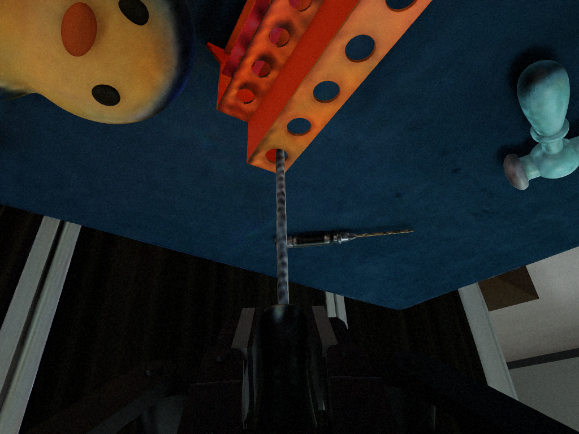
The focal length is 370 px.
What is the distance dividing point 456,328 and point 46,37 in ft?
3.440

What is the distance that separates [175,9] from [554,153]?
0.312 metres

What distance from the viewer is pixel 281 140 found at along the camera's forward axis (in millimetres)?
197

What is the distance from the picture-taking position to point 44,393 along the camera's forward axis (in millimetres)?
436

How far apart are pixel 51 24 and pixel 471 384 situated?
7.93 inches

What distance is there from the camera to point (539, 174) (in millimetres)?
327

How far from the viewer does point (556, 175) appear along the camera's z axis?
319 mm

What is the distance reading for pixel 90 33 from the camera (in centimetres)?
15.5

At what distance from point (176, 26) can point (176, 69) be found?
20 mm

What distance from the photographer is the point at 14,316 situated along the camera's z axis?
1.462 ft

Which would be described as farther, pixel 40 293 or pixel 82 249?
pixel 82 249

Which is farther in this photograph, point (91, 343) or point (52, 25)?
point (91, 343)

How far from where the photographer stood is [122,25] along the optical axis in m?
0.162

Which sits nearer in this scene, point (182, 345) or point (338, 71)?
point (338, 71)

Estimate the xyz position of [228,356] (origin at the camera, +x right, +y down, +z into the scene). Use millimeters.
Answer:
(-18, 40, 106)

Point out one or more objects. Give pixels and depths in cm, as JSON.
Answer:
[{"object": "small screwdriver", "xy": [301, 240], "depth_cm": 45.1}, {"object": "black screwdriver", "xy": [278, 383], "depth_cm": 13.3}, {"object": "orange rack", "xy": [282, 52], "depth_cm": 19.0}, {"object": "light blue toy hammer", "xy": [552, 151], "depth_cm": 31.0}]

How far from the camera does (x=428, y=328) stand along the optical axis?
91.1 centimetres

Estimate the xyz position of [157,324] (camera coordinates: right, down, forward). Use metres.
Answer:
(-0.196, 0.159, 0.549)
